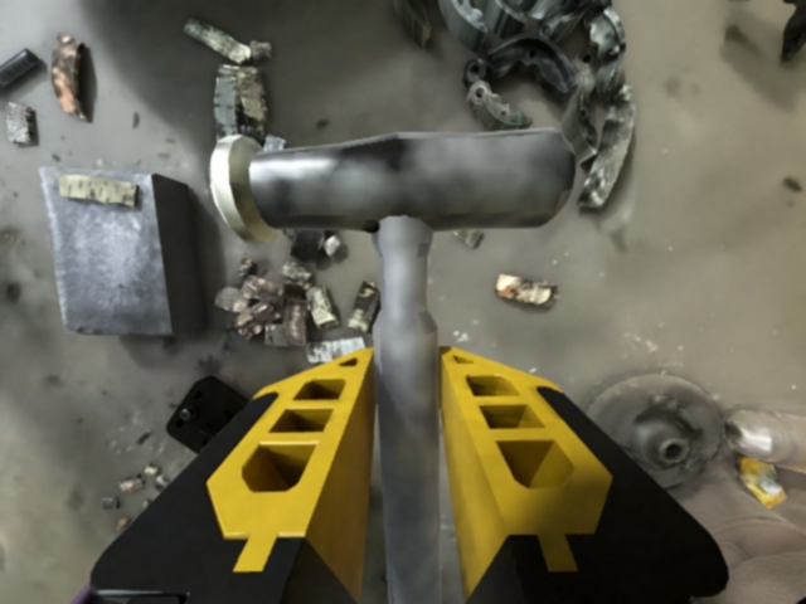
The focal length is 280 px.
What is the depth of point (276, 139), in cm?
23.2
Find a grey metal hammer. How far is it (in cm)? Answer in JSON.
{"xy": [391, 193], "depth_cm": 6.8}
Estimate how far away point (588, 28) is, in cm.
21.4
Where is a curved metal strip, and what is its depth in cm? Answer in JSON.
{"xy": [616, 151], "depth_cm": 21.2}
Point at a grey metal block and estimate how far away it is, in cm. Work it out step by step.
Location: (106, 248)
Opposite edges: (112, 171), (131, 334)
Apparent span = √((131 - 112)² + (334 - 171)²) = 164 px
Physical span ≈ 12.8 cm
Distance from the camera = focal length · physical span / apparent span = 280 · 12.8 / 164 = 21.9 cm
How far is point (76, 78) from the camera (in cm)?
22.7
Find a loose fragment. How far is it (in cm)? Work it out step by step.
Location: (228, 302)
Opposite edges: (216, 294), (249, 304)
Apparent span = √((249 - 216)² + (304 - 294)²) = 34 px
Physical span ≈ 3.1 cm
Distance from the camera = focal length · physical span / apparent span = 280 · 3.1 / 34 = 25.5 cm
